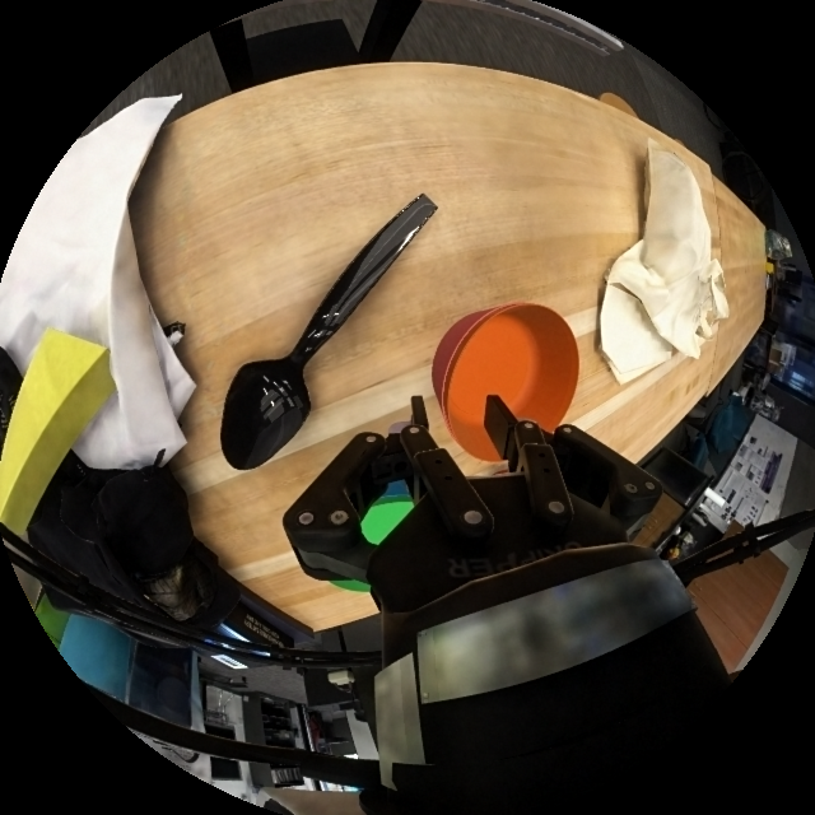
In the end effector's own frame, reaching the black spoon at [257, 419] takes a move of 13.2 cm to the left, 1.4 cm down and 1.5 cm forward.
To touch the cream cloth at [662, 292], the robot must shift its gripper 26.3 cm to the right, 9.5 cm up and 9.6 cm forward.
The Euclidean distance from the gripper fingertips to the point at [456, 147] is 19.9 cm.
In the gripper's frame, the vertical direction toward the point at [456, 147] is up.
